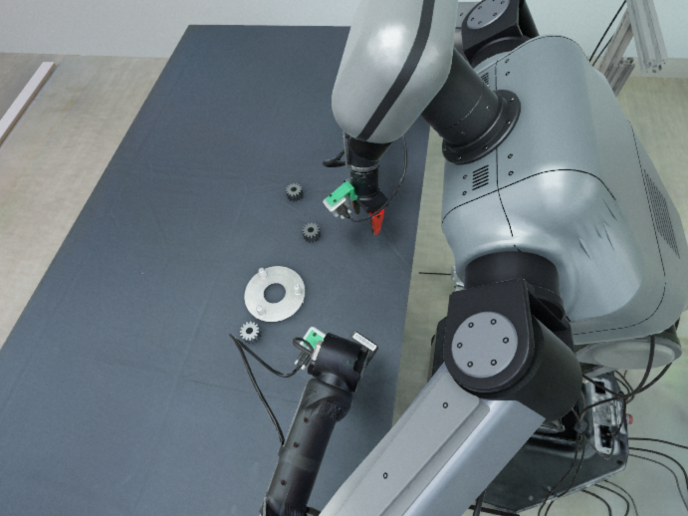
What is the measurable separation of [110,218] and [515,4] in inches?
40.18

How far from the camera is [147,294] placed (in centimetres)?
99.0

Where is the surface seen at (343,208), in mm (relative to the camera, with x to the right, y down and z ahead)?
(-4, -97, 858)

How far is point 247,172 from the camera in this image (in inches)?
45.71

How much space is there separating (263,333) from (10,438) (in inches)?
21.71

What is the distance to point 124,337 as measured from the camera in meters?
0.938

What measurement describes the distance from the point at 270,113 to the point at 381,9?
98.7cm

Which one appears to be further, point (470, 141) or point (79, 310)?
point (79, 310)

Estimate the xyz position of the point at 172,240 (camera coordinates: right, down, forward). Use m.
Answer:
(-0.432, -0.044, 1.064)

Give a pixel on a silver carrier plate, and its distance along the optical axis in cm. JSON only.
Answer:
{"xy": [296, 282], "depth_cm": 97.2}

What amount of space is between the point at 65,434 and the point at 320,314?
1.866 feet

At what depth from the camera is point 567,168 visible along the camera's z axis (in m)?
0.395

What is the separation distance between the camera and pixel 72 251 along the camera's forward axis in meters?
1.067

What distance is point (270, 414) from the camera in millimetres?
562

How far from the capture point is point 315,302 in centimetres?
95.3

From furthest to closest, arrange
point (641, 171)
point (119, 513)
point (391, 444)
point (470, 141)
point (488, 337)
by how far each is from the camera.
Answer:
point (119, 513) → point (641, 171) → point (470, 141) → point (391, 444) → point (488, 337)

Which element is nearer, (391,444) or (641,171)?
(391,444)

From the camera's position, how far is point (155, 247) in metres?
1.056
